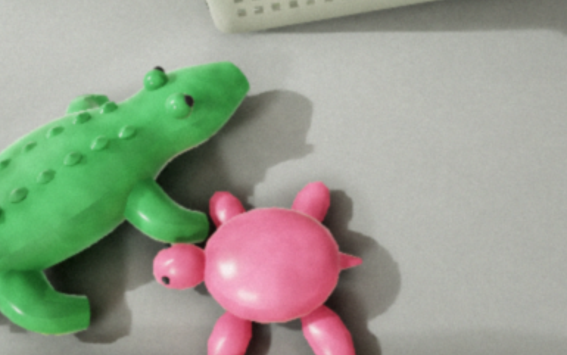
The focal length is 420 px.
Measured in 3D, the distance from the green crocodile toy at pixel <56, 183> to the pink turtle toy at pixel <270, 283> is 3 inches.
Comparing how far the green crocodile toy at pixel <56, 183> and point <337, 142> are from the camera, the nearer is the green crocodile toy at pixel <56, 183>.
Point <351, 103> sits 8 inches from the camera.
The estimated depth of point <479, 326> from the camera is 6 inches.
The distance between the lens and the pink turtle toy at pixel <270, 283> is 5 inches.
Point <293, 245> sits 6 inches from the camera.
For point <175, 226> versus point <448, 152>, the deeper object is point <448, 152>.
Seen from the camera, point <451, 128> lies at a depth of 8 inches.
